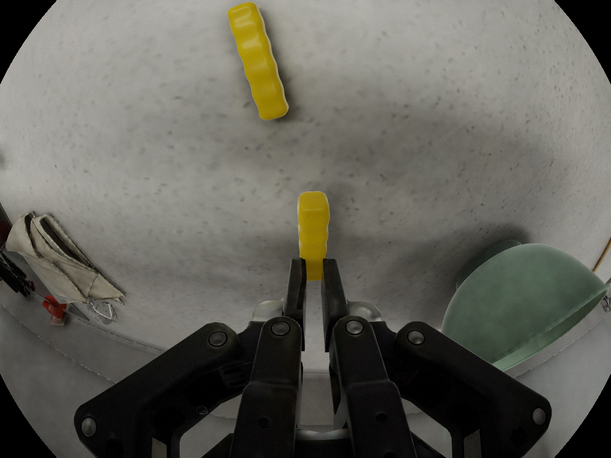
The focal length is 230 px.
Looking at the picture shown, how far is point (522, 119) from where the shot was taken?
80 mm

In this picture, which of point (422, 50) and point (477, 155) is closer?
point (422, 50)

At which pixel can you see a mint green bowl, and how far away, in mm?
(509, 292), 95 mm

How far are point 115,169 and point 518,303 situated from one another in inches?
9.71

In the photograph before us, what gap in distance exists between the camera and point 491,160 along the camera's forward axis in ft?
0.328

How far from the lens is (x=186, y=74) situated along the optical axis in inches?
3.04

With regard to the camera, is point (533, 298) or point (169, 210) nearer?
point (533, 298)

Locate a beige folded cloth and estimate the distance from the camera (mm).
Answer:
(76, 275), 177 mm

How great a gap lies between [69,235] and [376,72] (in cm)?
28.1

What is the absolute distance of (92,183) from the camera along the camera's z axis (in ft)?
0.364

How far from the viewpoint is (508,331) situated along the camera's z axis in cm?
8.1

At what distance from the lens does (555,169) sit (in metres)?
0.095

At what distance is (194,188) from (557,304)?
0.208 m

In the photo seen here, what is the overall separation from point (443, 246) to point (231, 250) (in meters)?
0.148

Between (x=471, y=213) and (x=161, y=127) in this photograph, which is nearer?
(x=161, y=127)

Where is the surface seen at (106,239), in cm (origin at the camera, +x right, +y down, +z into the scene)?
(-16.9, 0.9, 14.7)

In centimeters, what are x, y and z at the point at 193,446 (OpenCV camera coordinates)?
(-19.5, 37.8, 24.4)

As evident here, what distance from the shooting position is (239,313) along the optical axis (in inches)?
8.29

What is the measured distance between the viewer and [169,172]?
110 mm
